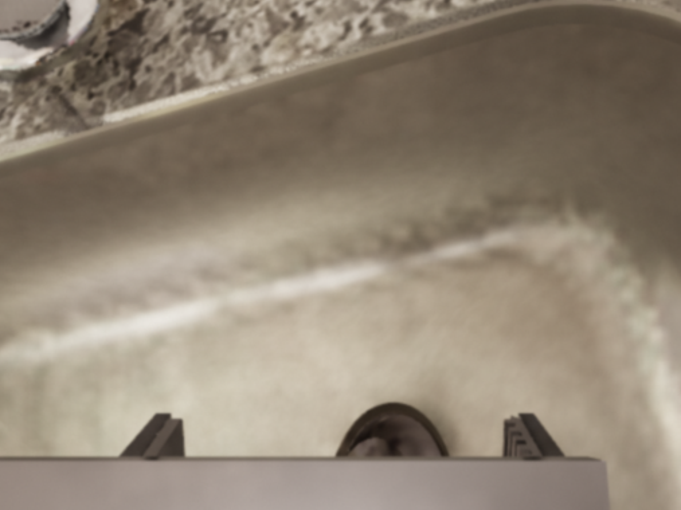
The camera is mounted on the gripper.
From the camera's point of view, which is nearer: the spot at (x=321, y=200) or the spot at (x=54, y=364)? -> the spot at (x=321, y=200)
Could you figure out which of the spot at (x=337, y=130) and the spot at (x=458, y=210) is farther away? -> the spot at (x=458, y=210)
From this vantage point, how far off is the spot at (x=661, y=404), in mm? -> 218 millimeters
Looking at this photo, would you say the spot at (x=112, y=27) is nearer to the camera than the spot at (x=83, y=365)? -> yes
Between the spot at (x=112, y=27) and the spot at (x=83, y=365), what's the distance, in mm? -> 157 millimeters
Q: distance between the spot at (x=458, y=210) and the spot at (x=337, y=130), in mm? -> 80 millimeters
